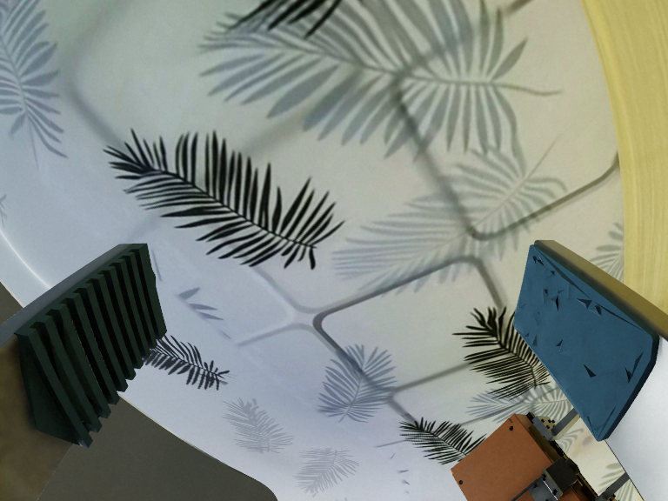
(1) How far is the spot at pixel <666, 451> from me, looking through this camera? No need to be exact. Say it as you would aloud.
Solution: Three centimetres.
(2) Is the spot at pixel <644, 210> more distant from the camera than 14 centimetres?
Solution: Yep.
(3) The spot at pixel <157, 320> and the spot at pixel <514, 437>: which is further from the camera?
Solution: The spot at pixel <514, 437>.
(4) Which lies at the greater depth: the spot at pixel <156, 333> or the spot at pixel <617, 32>?
Solution: The spot at pixel <617, 32>.
(5) Compute the depth of the spot at pixel <603, 357> in camera coordinates. No need to be exact. Say it as you would aloud.
Solution: Four centimetres.
(6) How far would I have to move to get from the spot at pixel <617, 32> to the spot at pixel <603, 357> in a straight line? No need to be exact. Say it as you would aloud.
Solution: Twenty-eight centimetres.
